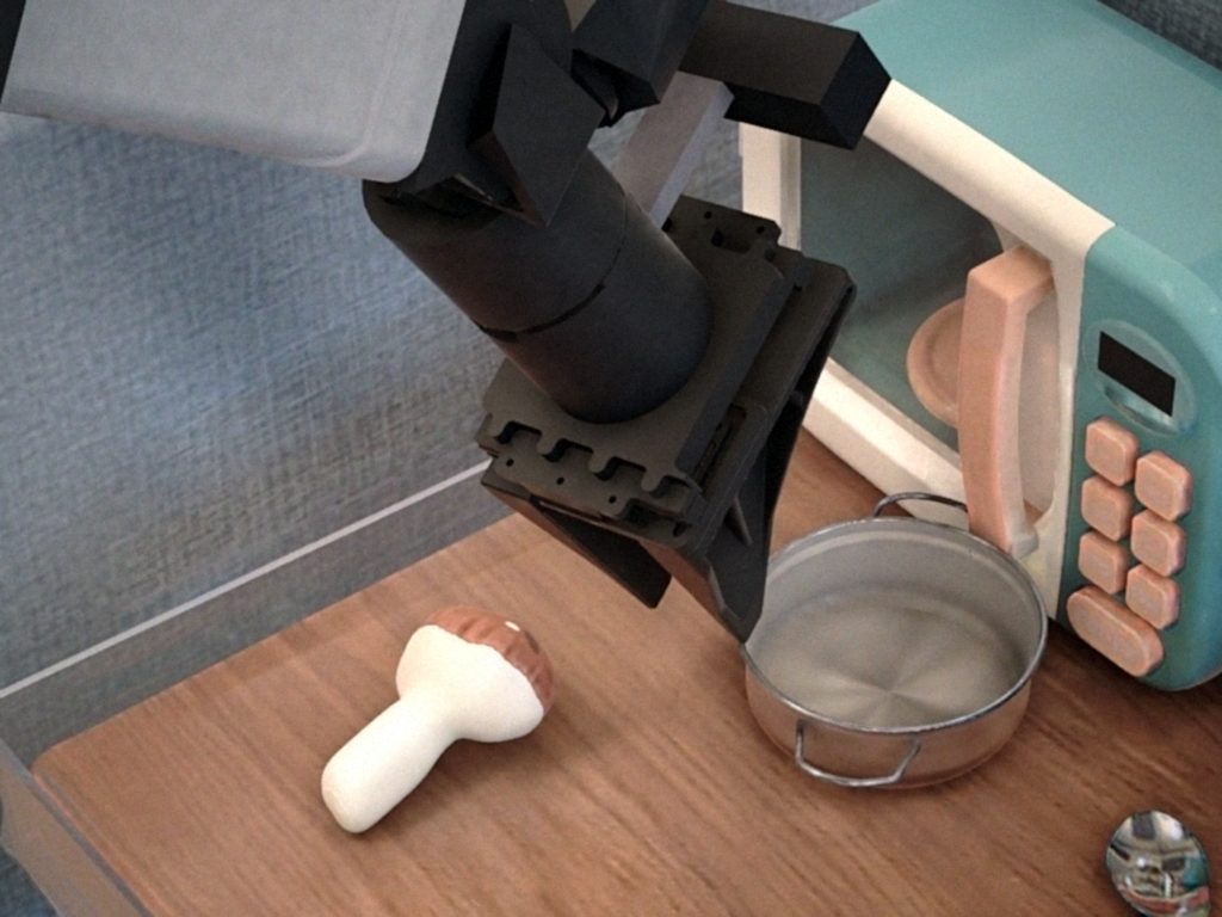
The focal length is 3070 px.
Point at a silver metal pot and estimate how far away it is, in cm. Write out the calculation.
Position in the image: (892, 685)
Endpoints: (753, 712), (1036, 585)
Span in the image = sqrt((1036 - 753)**2 + (712 - 585)**2) = 310 px
Actual span ~ 9.9 cm
Depth = focal length * actual span / span in the image = 3070 * 9.9 / 310 = 98.0 cm
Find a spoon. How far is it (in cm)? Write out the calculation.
Position in the image: (1149, 839)
Endpoints: (1107, 863), (1206, 863)
Span in the image = 1206 - 1107 = 99 px
Actual span ~ 3.0 cm
Depth = focal length * actual span / span in the image = 3070 * 3.0 / 99 = 93.0 cm
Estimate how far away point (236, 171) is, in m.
1.040
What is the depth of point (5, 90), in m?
0.587
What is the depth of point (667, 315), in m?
0.864
